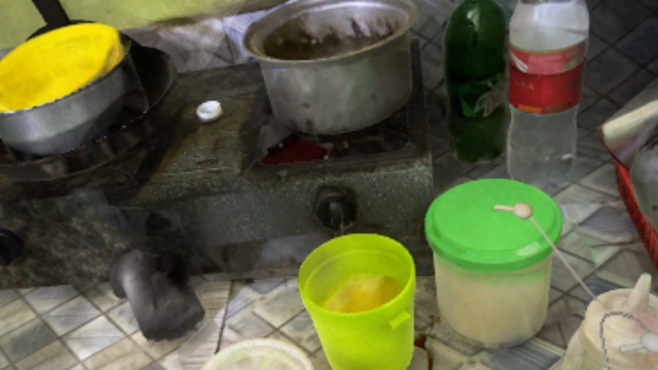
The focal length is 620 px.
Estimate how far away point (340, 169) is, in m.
0.72
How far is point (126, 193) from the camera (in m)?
0.78
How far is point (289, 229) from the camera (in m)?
0.79
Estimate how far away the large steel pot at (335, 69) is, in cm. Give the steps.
Physical size: about 17.6 cm
Opposite edges: (263, 75), (410, 46)
Size in pixels = sqrt((410 - 263)^2 + (75 - 46)^2) = 150 px
Distance = focal length * physical size / size in pixels = 620 * 17.6 / 150 = 72.7 cm
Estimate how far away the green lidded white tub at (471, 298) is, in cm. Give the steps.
Physical size: about 11.9 cm
Opposite edges: (437, 299), (547, 299)
Size in pixels = 547 - 437 = 110 px
Distance = focal length * physical size / size in pixels = 620 * 11.9 / 110 = 67.1 cm
